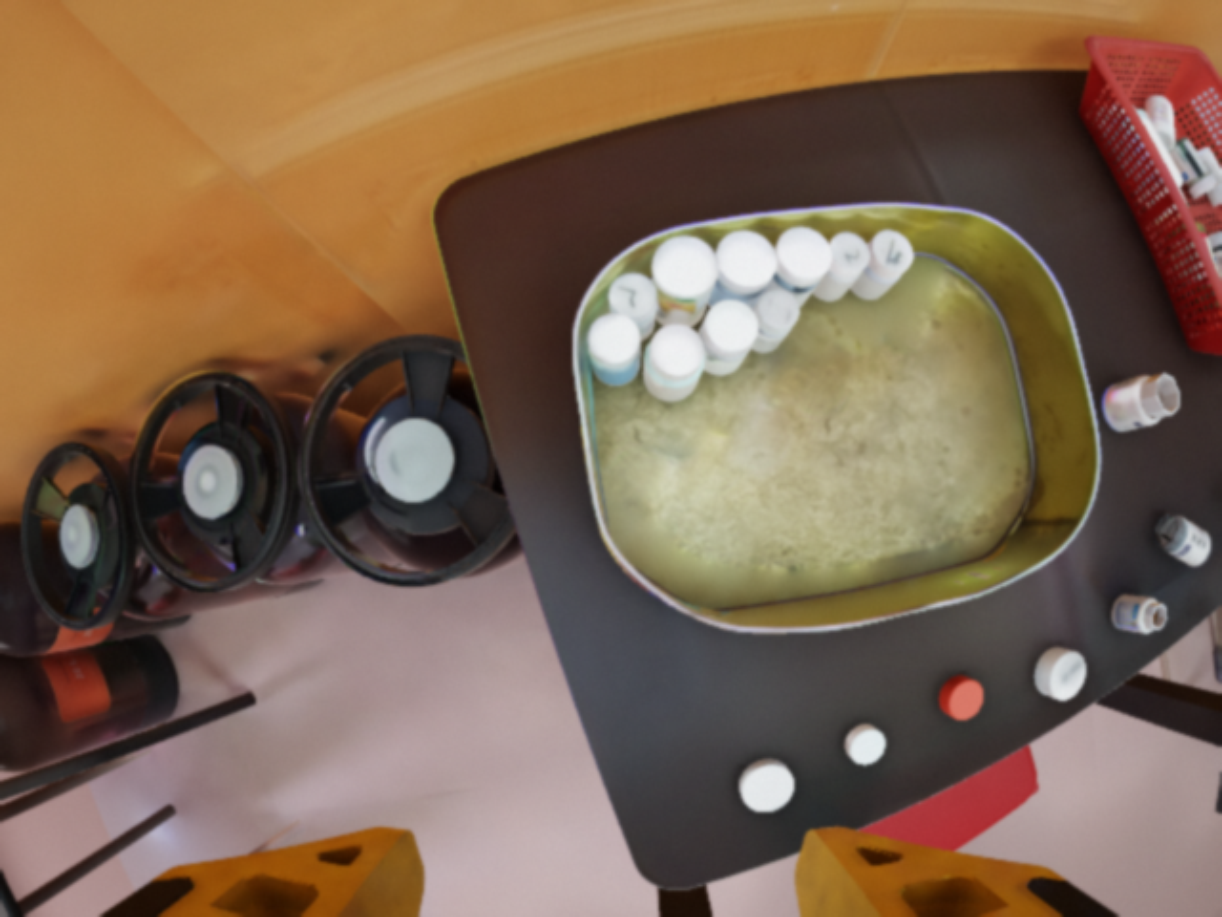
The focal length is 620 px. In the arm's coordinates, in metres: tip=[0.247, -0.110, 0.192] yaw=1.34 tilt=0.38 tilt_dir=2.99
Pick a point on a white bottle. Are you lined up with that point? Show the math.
White bottle: at (1144, 400)
Going straight down, the gripper lands at: (625, 614)
Error right in the image ≈ 0.359 m
Error up in the image ≈ 0.125 m
Image right, in the arm's axes = (cos(yaw), sin(yaw)) = (cos(1.34), sin(1.34)) = (0.229, 0.973)
Image up, in the arm's axes = (-sin(yaw), cos(yaw)) = (-0.973, 0.229)
Move = error right × image right + error up × image up = 0.359 × (0.229, 0.973) + 0.125 × (-0.973, 0.229) = (-0.039, 0.378) m
New position = tip + move = (0.247, -0.110) + (-0.039, 0.378) = (0.208, 0.268) m
Distance to move = √((-0.039)² + 0.378²) = 0.380 m
Lined up (within 0.02 m)? 0.380 ≥ 0.02, so no
